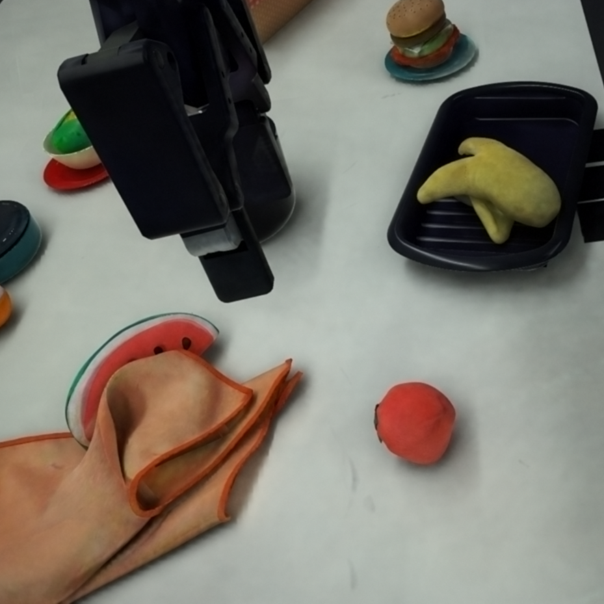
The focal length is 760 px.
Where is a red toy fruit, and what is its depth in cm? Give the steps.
Location: (413, 428)
Edge pixels: (375, 408), (451, 433)
Apparent size = sqrt((451 - 375)^2 + (433 - 408)^2) = 80 px
Physical size: about 5.4 cm
Distance from the camera = focal length * physical size / apparent size = 760 * 5.4 / 80 = 51.3 cm
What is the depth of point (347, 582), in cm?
47.9
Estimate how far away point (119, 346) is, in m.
0.591
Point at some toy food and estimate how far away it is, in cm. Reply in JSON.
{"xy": [456, 33], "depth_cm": 85.3}
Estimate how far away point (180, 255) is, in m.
0.732
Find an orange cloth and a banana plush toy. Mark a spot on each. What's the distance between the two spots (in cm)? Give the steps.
Orange cloth: at (143, 506), depth: about 53.0 cm
Banana plush toy: at (501, 189), depth: about 61.5 cm
Gap across the image: about 34.7 cm
Depth gap = 61.5 - 53.0 = 8.5 cm
Straight-line distance = sqrt(gap across the image^2 + depth gap^2) = sqrt(34.7^2 + 8.5^2) = 35.7 cm
